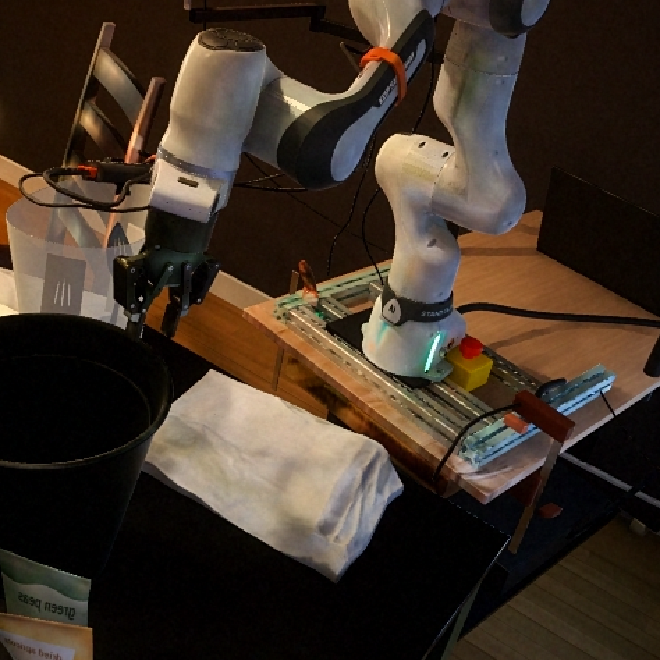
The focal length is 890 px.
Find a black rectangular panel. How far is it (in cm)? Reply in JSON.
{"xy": [581, 229], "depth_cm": 201.6}
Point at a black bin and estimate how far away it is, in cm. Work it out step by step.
Pixel: (42, 418)
Edge pixels: (7, 314), (107, 559)
Span in pixels = √((107 - 7)² + (559 - 314)²) = 265 px
Real span ≈ 31.8 cm
Distance = focal length × real span / span in pixels = 890 × 31.8 / 265 = 106.8 cm
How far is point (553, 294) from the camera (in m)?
1.979
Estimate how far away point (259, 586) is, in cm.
114.1
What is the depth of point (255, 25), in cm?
266.3
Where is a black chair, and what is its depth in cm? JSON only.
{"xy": [106, 63], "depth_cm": 206.8}
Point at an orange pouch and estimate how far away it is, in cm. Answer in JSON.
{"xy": [36, 648], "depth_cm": 84.8}
